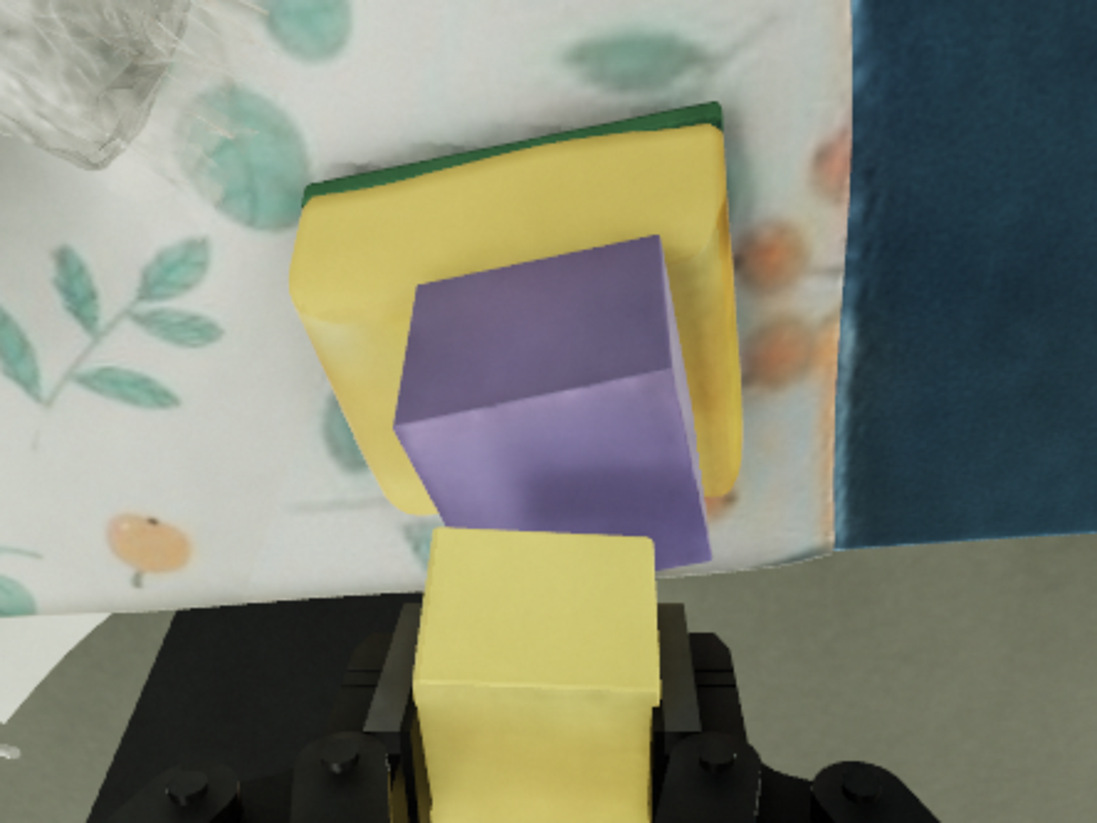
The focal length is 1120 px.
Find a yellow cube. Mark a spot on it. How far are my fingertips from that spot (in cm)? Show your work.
Where the fingertips would meet: at (544, 669), depth ≈ 18.7 cm
Yellow cube: at (515, 750), depth ≈ 16.5 cm
Ahead = object depth - fingertip depth = 16.5 - 18.7 = -2.2 cm
Right of the fingertips ≈ -0.3 cm
Down from the fingertips ≈ 0.9 cm
Total distance = sqrt(ahead^2 + right^2 + down^2) = sqrt((-2.2)^2 + (-0.3)^2 + 0.9^2) = 2.4 cm
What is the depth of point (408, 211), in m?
0.250
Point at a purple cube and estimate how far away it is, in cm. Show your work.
Position in the image: (611, 436)
Edges: (402, 448), (689, 396)
Size in pixels = sqrt((689 - 402)^2 + (448 - 396)^2) = 292 px
Physical size ≈ 5.5 cm
Depth = focal length * physical size / size in pixels = 1120 * 5.5 / 292 = 21.1 cm
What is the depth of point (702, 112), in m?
0.241
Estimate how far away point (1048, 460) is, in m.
0.317
